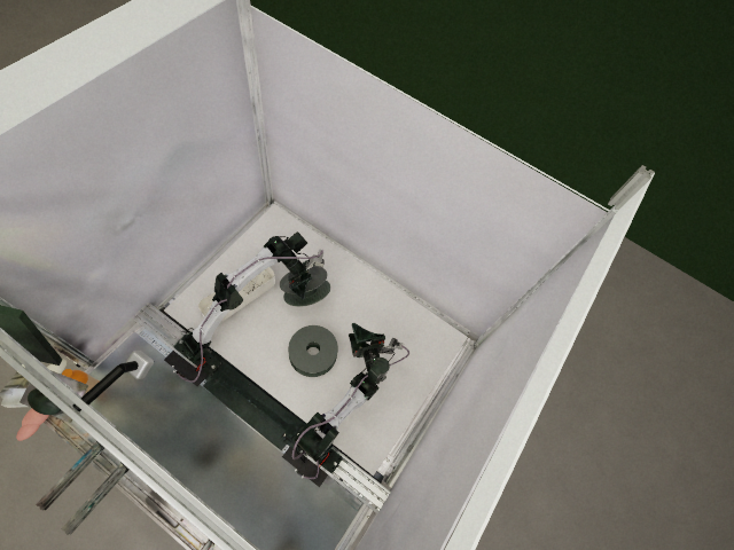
Compare the depth of the dark grey spool seen at (326, 346) and the spot at pixel (64, 251); which is closer to the camera? the spot at pixel (64, 251)
Compare the depth of the spot at pixel (129, 344) and the spot at pixel (374, 361); which is closer to the camera? the spot at pixel (374, 361)
Compare the depth of the spot at pixel (481, 152) and the spot at pixel (337, 387); which is closer to the camera? the spot at pixel (481, 152)
How far is the dark grey spool seen at (326, 346) away from the spot at pixel (129, 344)? 0.79 m
Estimate the camera's range to the spot at pixel (114, 172). 1.35 m
Distance of the spot at pixel (103, 133) from the lens? 1.24 m
